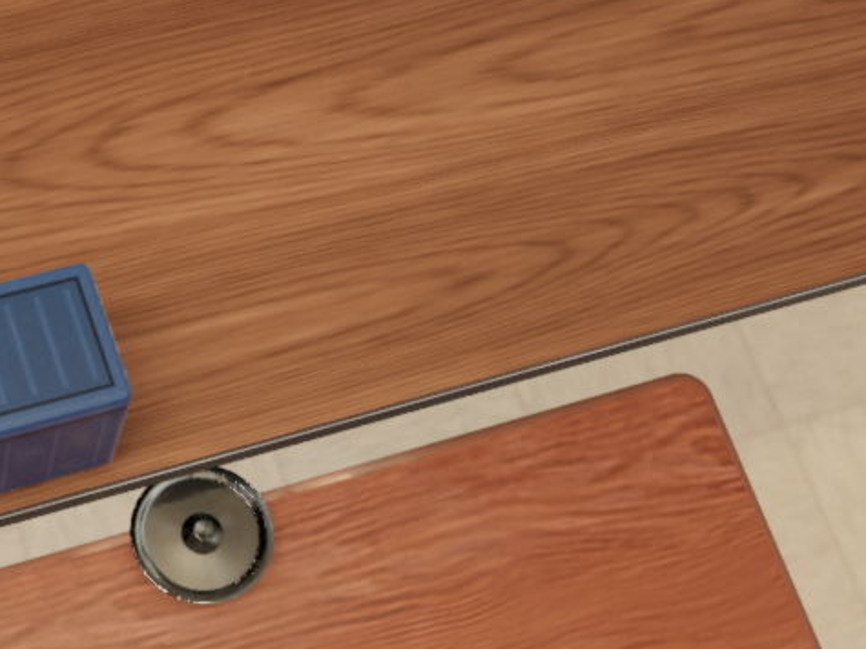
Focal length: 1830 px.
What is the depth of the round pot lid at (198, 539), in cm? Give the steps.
Real size ≈ 9.8 cm
Edge pixels: (135, 558), (271, 519)
Apparent size = √((271 − 135)² + (558 − 519)²) = 141 px
Distance = focal length × real size / apparent size = 1830 × 9.8 / 141 = 127.2 cm
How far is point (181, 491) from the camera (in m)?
1.25
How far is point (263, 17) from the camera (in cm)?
128.1
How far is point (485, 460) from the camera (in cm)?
129.6
